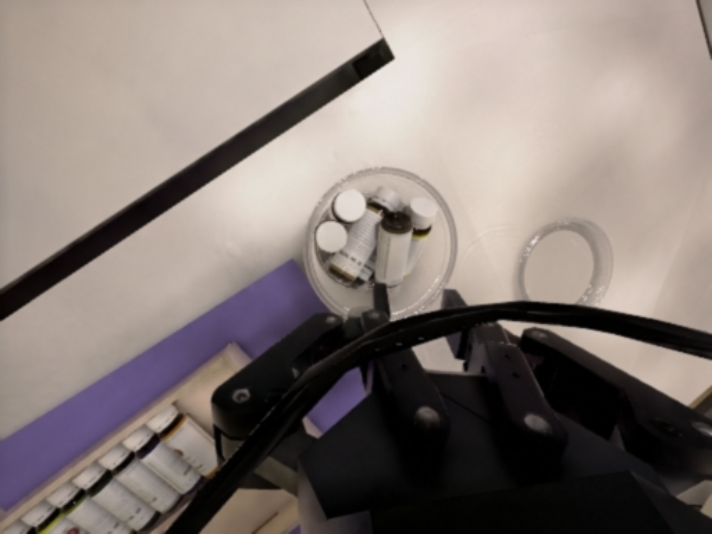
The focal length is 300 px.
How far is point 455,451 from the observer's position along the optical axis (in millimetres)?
68

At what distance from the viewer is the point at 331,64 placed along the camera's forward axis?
0.838 feet

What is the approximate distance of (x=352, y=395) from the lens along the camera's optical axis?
308 millimetres

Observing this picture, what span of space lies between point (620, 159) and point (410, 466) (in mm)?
426

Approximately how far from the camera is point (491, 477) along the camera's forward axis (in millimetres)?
63

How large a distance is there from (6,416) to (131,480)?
11.7 cm

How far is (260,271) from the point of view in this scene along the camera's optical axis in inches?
10.69

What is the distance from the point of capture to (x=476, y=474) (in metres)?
0.063

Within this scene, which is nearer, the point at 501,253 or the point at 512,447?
the point at 512,447

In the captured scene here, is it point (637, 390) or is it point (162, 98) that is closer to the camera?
point (637, 390)

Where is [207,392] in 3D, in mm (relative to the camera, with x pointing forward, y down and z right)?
(275, 117, -137)

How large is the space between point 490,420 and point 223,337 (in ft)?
0.822

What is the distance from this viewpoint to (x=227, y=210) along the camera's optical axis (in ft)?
0.844

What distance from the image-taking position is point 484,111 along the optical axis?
11.46 inches

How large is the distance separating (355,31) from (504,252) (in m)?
0.256

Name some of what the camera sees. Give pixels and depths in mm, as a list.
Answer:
- white bottle (387, 269): 231 mm
- wooden tray (195, 402): 274 mm

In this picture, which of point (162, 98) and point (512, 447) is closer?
point (512, 447)

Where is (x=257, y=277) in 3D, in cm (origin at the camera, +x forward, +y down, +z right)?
(27.2, 1.0, -9.0)
